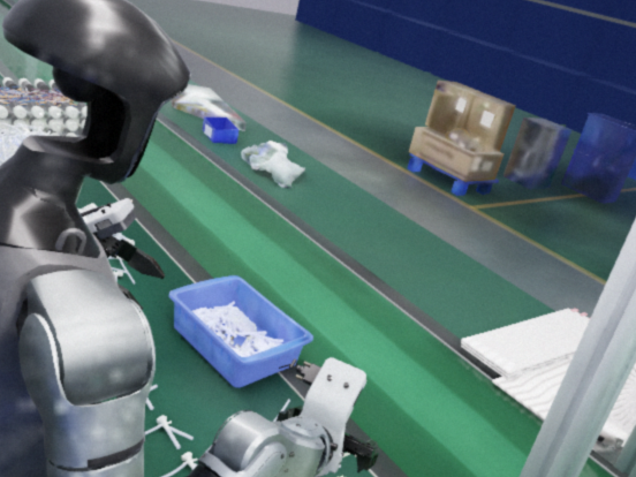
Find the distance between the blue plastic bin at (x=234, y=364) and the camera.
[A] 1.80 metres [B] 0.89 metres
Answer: B
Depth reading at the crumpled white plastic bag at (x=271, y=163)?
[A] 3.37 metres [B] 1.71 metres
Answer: B
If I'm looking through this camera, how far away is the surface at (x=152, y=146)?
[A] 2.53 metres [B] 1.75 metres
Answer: B
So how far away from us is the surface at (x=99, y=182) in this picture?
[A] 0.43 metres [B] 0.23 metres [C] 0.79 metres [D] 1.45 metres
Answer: D
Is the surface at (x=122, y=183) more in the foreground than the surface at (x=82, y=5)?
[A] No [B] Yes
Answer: A
